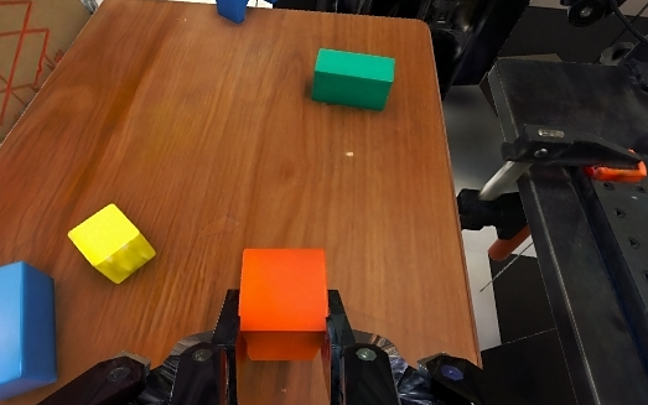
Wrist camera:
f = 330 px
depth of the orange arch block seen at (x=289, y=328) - 4.0 inches.
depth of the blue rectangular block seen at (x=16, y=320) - 5.5 inches.
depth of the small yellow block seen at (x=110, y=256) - 6.4 inches.
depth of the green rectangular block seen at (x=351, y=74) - 10.3 inches.
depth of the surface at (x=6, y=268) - 5.9 inches.
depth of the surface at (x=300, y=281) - 4.4 inches.
